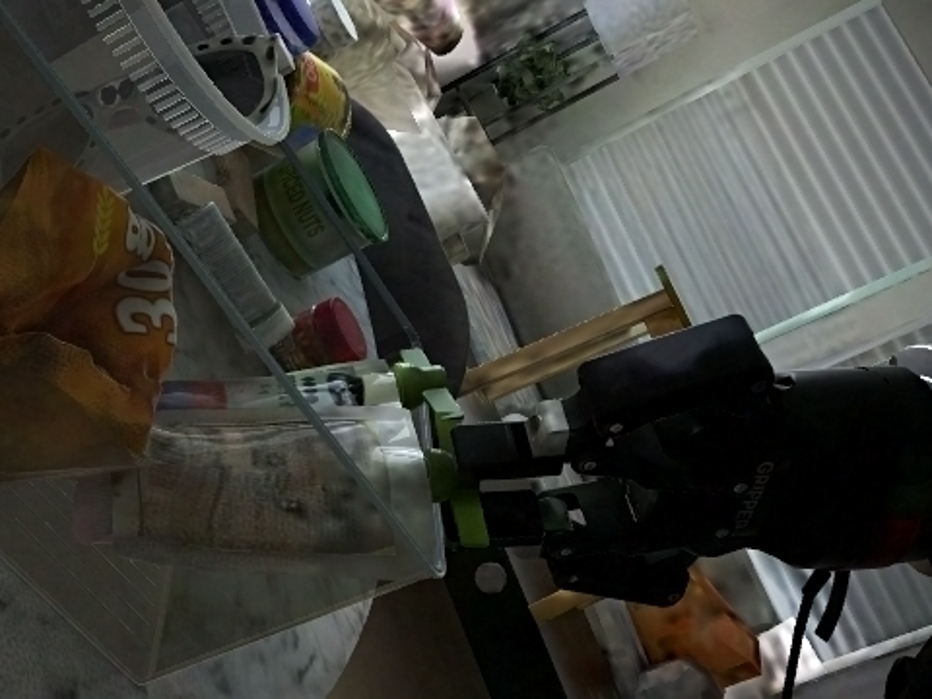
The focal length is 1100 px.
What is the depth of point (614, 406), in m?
0.361
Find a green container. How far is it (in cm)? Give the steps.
Position in the image: (334, 146)
Edge pixels: (324, 130), (380, 242)
Span in the image = sqrt((380 - 324)**2 + (242 - 130)**2) = 125 px
Real span ~ 8.7 cm
Depth = focal length * real span / span in the image = 1100 * 8.7 / 125 = 76.6 cm
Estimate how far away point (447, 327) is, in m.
1.018
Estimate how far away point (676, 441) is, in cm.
38.7
